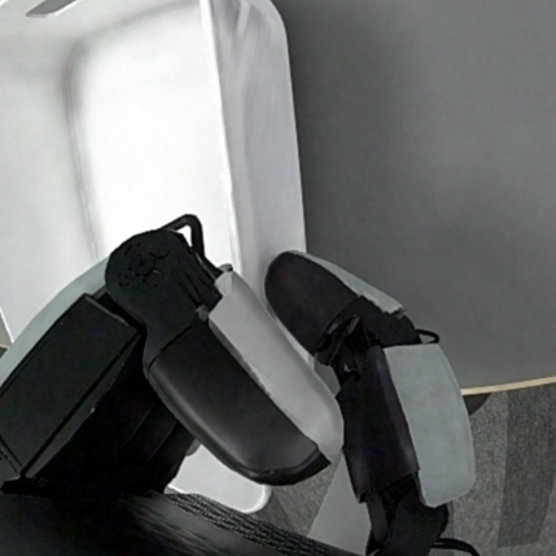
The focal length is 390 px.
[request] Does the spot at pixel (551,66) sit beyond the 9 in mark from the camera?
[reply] nope
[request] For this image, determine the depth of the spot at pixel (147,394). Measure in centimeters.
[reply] approximately 6.2 cm
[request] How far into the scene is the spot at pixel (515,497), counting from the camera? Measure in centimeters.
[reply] approximately 123.4 cm
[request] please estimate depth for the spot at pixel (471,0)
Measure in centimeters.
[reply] approximately 13.7 cm
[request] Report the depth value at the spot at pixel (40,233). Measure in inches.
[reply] approximately 9.6 in
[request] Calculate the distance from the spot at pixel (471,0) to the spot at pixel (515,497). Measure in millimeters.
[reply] approximately 1767 mm
